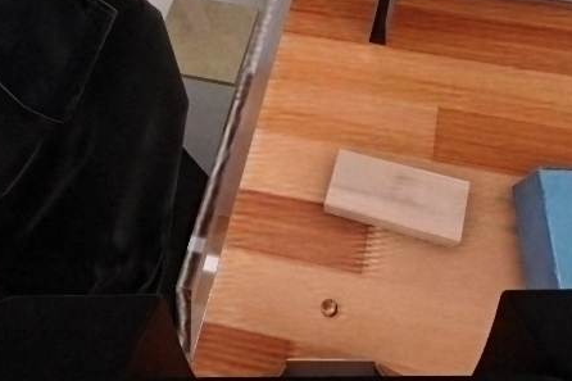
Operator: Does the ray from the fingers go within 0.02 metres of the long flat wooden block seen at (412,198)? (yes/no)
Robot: No.
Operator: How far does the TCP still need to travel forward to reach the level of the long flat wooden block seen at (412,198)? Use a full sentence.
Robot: Along the tool axis, the long flat wooden block seen at (412,198) sits beyond the tool tip by 6.5 centimetres.
